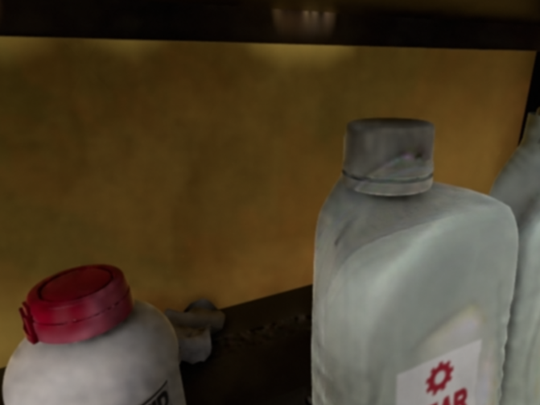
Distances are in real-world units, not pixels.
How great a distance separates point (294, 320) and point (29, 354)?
258 mm

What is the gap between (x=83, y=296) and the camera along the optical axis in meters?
0.177

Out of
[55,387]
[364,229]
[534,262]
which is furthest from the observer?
[534,262]

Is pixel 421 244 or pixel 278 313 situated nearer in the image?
pixel 421 244

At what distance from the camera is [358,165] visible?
0.139m

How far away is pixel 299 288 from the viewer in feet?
1.474

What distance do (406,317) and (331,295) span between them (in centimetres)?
3.4

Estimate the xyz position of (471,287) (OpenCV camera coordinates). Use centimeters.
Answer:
(9.7, 4.1, 16.3)

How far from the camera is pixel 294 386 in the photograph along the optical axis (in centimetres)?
30.5

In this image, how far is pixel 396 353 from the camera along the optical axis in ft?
0.517

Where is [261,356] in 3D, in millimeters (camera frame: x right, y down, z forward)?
(-6, 146, 344)

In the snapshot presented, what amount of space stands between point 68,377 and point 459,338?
18.1 centimetres

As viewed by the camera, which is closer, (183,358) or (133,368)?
(133,368)

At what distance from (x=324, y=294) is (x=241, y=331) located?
23.7cm

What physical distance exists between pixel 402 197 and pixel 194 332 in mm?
273

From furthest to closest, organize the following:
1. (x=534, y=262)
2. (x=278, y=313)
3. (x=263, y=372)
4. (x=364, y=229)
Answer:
(x=278, y=313)
(x=263, y=372)
(x=534, y=262)
(x=364, y=229)

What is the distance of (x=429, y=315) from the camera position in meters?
0.159

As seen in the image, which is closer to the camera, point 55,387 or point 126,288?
point 55,387

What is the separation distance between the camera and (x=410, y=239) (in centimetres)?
14.5

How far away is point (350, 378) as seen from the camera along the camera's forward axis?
15.9 centimetres

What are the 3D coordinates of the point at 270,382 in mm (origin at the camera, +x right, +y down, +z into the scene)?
(2, 156, 313)

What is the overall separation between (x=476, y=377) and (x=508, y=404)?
0.067 meters

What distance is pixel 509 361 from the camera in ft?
0.691
